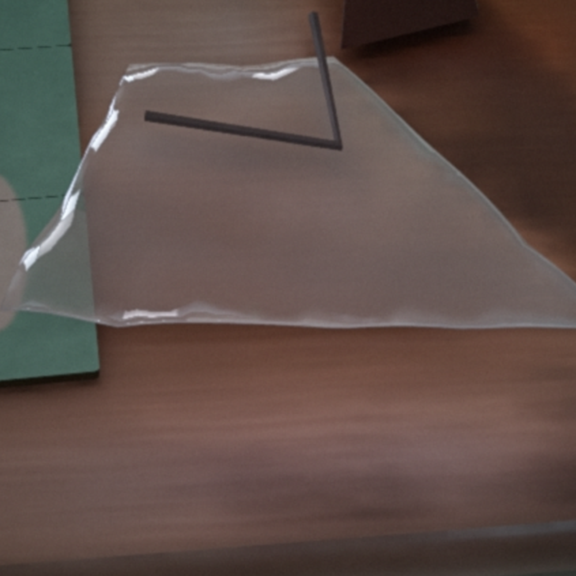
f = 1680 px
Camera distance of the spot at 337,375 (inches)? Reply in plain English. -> Close to 13.4 inches.
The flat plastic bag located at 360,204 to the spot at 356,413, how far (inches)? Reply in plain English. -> roughly 2.1 inches
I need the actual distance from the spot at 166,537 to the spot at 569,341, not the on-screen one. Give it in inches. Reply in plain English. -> Straight line: 3.7 inches.
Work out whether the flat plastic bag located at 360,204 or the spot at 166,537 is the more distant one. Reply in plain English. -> The flat plastic bag located at 360,204 is more distant.
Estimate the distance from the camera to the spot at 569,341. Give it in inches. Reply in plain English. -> It's about 13.7 inches away.
